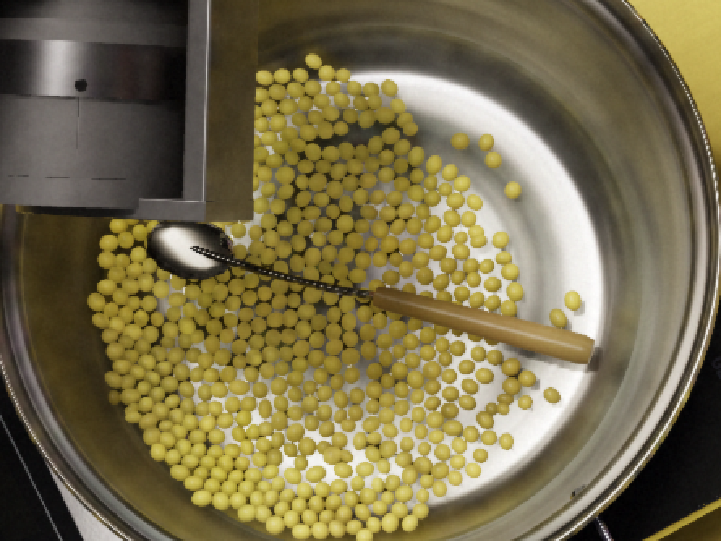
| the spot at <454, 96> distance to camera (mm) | 1026 |
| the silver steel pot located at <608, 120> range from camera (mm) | 992 |
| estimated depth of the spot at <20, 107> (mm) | 787 |
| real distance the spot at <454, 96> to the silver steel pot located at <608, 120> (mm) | 71 |
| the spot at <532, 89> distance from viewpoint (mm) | 1013 |
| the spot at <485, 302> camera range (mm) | 997 |
